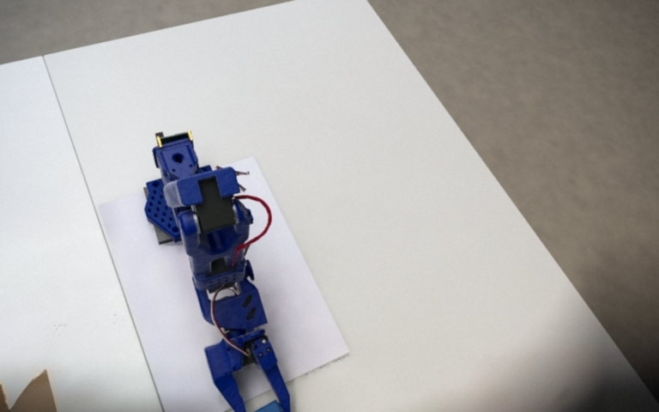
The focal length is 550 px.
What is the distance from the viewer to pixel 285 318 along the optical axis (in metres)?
0.653

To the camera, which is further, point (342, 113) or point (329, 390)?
point (342, 113)

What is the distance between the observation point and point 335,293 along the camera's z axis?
68.0 cm

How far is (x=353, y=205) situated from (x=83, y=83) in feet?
1.389

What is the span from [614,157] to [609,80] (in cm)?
37.0

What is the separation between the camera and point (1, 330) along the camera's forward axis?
0.604m

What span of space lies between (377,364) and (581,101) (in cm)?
167.7

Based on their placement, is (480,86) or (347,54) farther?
(480,86)

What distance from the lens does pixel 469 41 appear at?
2059 mm

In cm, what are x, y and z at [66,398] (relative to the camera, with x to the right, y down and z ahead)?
(-27.6, 20.2, 57.9)

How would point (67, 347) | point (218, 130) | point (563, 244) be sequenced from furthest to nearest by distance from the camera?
point (563, 244) > point (218, 130) > point (67, 347)

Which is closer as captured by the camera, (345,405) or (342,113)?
(345,405)

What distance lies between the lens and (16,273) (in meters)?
0.638

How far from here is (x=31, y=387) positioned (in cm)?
57.9

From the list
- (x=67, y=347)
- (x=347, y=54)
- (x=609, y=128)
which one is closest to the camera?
(x=67, y=347)

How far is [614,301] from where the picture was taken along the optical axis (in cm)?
158.2

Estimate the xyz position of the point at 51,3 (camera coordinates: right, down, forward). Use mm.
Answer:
(-941, -686, 1864)

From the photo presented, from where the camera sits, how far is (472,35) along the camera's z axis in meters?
2.078

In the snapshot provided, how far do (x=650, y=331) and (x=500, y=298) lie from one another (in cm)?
110.7

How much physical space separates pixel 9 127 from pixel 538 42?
1913 millimetres

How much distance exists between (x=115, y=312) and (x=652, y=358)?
145.8cm

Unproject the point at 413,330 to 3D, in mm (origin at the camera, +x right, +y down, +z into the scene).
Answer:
(102, 152, 670)

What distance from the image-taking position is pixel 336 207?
74.4cm
